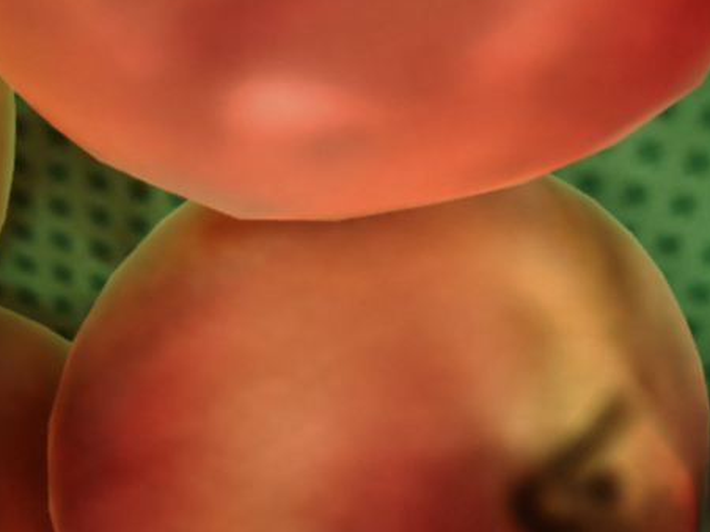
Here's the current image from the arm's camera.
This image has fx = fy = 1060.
Report the depth value at the spot at pixel (x=204, y=179). Tell me briefly.
=> That's 8.1 centimeters.
What depth does the camera see the spot at pixel (x=399, y=517) at? Tell me briefly.
=> 9.5 centimeters, roughly.
Could you tell me how far apart the spot at pixel (x=613, y=512) and the spot at pixel (x=550, y=229) really are? Tell me briefly.
=> That's roughly 2.9 centimeters.
Which of the two, the spot at pixel (x=399, y=143) or the spot at pixel (x=550, y=229), is further from the camera? Tell me briefly.
=> The spot at pixel (x=550, y=229) sits farther back.
